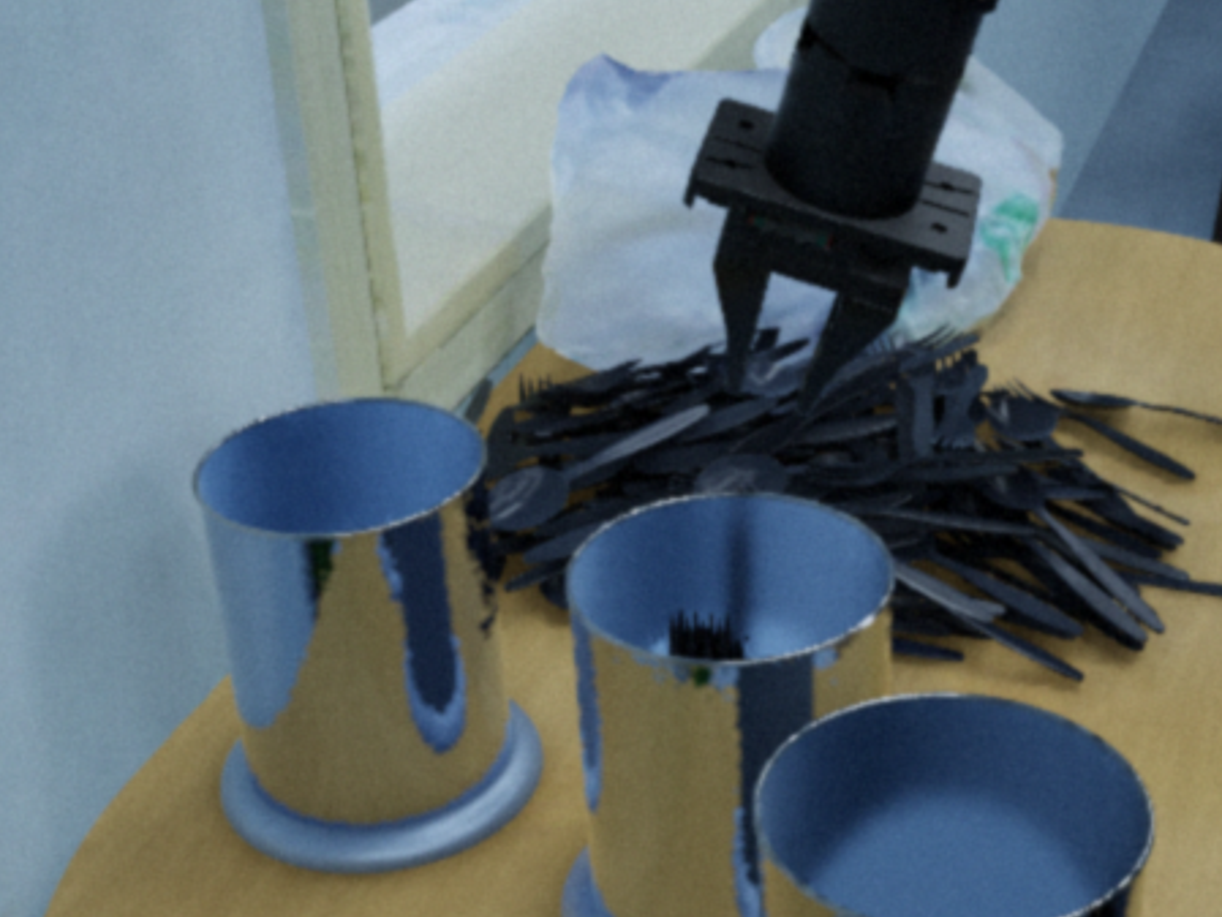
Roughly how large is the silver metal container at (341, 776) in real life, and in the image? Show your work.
Actual span ≈ 21.9 cm
Edges: (348, 397), (390, 870)
Apparent span = √((390 - 348)² + (870 - 397)²) = 475 px
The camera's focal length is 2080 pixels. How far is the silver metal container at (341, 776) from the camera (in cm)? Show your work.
Distance = focal length × actual span / apparent span = 2080 × 21.9 / 475 = 95.9 cm
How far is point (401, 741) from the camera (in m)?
0.91
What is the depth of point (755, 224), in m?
0.72
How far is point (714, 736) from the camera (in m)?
0.77
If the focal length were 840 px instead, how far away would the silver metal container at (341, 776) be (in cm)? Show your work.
Distance = focal length × actual span / apparent span = 840 × 21.9 / 475 = 38.7 cm
